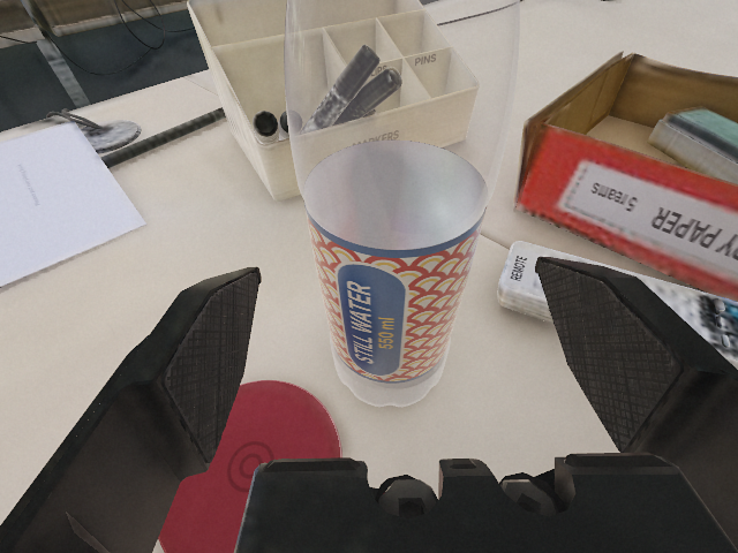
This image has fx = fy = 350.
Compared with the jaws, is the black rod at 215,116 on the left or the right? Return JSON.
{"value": "left"}

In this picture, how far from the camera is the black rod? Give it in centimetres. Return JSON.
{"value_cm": 41.3}

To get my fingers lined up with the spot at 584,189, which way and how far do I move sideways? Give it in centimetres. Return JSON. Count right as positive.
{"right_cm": 14.8}

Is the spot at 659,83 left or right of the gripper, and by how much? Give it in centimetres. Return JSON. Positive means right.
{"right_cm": 28.7}

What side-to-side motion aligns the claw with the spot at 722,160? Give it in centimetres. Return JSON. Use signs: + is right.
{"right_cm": 29.5}

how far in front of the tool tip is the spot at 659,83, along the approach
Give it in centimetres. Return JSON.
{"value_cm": 31.7}

